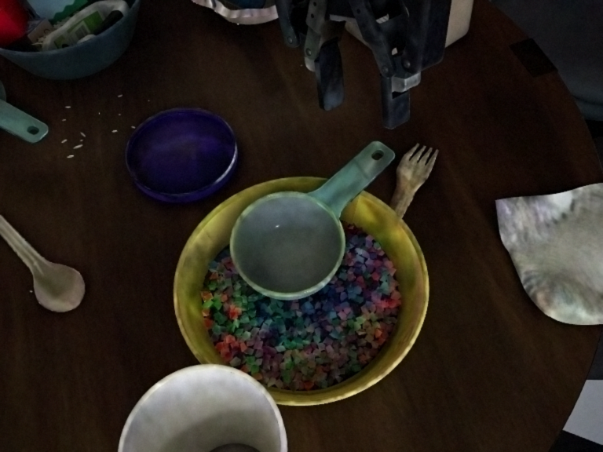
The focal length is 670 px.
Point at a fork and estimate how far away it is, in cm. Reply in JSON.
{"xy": [410, 176], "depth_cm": 57.4}
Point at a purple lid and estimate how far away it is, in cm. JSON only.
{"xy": [206, 143], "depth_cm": 61.8}
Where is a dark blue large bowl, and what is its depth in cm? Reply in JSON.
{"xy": [82, 63], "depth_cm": 63.9}
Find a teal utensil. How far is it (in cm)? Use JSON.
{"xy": [270, 231], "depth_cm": 51.3}
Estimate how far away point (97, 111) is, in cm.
65.1
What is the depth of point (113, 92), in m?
0.66
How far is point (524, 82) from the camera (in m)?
0.64
